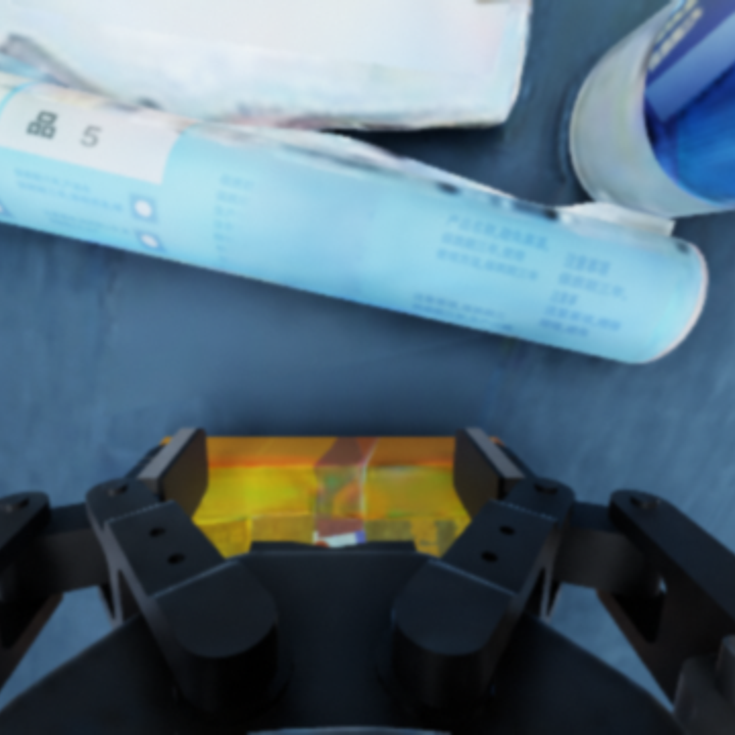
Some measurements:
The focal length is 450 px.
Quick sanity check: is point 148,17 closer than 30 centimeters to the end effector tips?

Yes

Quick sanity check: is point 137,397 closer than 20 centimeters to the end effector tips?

Yes

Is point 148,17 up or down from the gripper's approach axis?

Up

